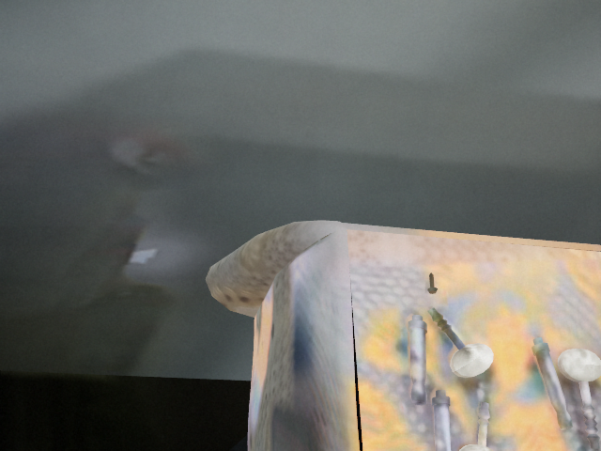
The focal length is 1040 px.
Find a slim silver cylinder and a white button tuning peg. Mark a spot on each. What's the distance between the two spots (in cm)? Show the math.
Slim silver cylinder: at (421, 396), depth ≈ 43.2 cm
White button tuning peg: at (471, 353), depth ≈ 44.5 cm
Difference in the image plane ≈ 2.8 cm
Depth difference = 44.5 - 43.2 = 1.3 cm
Total distance = √(difference in the image plane² + depth difference²) = √(2.8² + 1.3²) = 3.1 cm
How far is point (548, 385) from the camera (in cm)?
45.5
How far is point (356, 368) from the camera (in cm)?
45.6
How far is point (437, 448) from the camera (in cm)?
42.7
